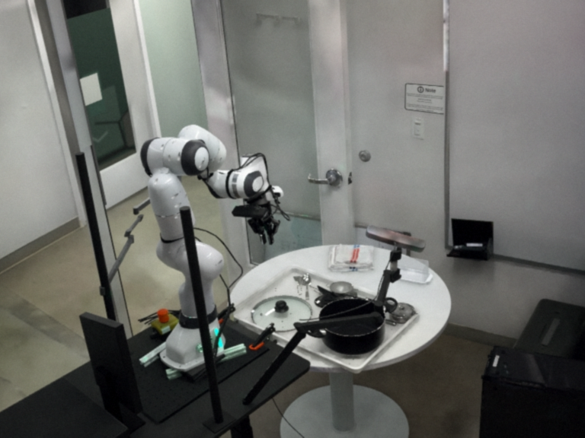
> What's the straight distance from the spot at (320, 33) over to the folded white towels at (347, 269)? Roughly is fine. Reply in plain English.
Between the spot at (320, 33) and the folded white towels at (347, 269), the distance is 3 feet.
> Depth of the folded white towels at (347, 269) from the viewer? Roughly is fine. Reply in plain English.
The folded white towels at (347, 269) are at a depth of 10 feet.
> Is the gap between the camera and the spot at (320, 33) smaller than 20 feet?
yes
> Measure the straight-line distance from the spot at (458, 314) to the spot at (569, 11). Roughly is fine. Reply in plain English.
Going straight from the spot at (458, 314) to the spot at (569, 11) covers 5 feet.
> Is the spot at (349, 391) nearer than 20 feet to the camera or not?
yes
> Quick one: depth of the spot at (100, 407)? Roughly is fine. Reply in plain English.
Along the camera's viewing axis, the spot at (100, 407) is 6 feet out.
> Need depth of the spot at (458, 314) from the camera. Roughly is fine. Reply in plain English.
The depth at the spot at (458, 314) is 12 feet.
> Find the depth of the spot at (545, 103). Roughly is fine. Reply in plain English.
The depth of the spot at (545, 103) is 10 feet.
